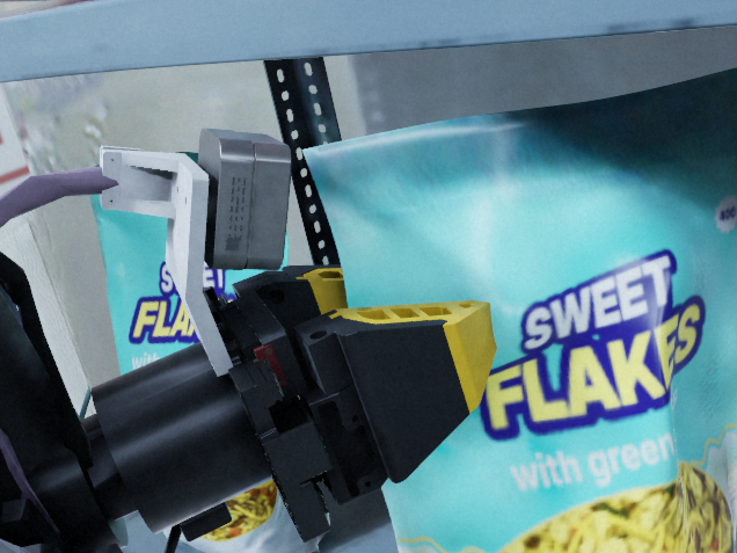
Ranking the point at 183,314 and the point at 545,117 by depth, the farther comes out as the point at 183,314.
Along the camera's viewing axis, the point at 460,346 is 306 mm out.
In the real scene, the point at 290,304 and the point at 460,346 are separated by 75 mm, point to point.
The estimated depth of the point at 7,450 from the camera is 260 mm.
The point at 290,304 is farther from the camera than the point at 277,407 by 46 mm.
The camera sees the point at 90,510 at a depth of 293 mm.
